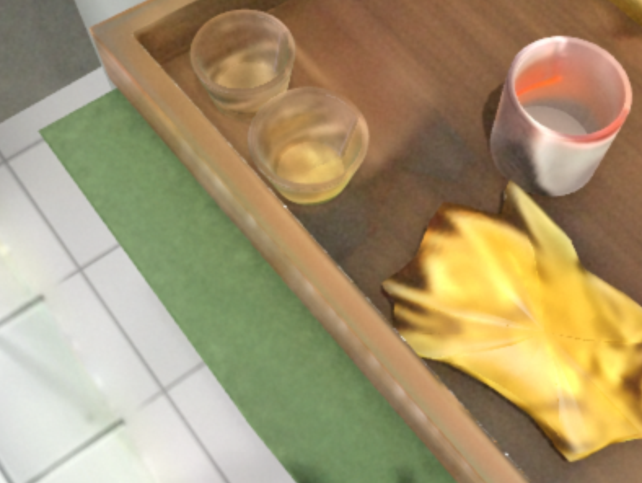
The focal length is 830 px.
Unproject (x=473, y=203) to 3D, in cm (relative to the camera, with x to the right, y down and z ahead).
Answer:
(8.6, -2.2, 46.6)

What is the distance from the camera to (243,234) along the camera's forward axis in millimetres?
469

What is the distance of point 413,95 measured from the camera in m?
0.499

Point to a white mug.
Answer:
(572, 82)

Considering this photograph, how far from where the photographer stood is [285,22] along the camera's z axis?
1.722ft

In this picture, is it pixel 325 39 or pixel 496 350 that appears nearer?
pixel 496 350

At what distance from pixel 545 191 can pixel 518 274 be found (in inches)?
2.66

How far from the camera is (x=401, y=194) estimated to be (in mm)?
470

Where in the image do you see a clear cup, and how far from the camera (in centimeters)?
(246,53), 50.1 centimeters

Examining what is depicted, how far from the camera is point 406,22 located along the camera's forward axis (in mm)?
524

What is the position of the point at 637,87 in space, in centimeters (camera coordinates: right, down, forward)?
(19.2, -9.3, 49.9)

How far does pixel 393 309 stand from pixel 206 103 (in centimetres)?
17.0

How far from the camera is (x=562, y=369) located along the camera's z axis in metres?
0.401

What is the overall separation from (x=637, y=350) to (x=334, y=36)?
0.260 meters

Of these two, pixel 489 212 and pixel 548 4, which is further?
pixel 548 4

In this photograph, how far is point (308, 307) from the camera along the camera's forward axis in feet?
1.458

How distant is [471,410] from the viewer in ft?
1.359

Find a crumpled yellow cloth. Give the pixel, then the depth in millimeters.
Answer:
(551, 346), 405 millimeters

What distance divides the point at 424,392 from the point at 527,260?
0.305ft

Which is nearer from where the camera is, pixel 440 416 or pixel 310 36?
pixel 440 416
